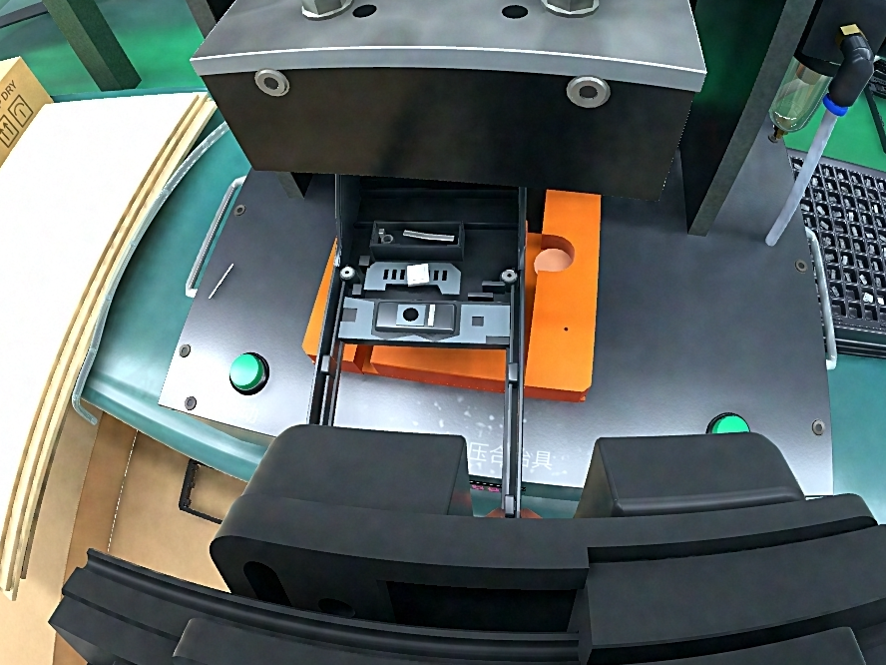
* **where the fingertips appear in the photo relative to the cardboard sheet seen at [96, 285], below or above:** below
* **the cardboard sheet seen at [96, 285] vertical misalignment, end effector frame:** down 1.6 cm
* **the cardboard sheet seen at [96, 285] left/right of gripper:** left
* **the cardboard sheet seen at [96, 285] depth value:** 34.5 cm
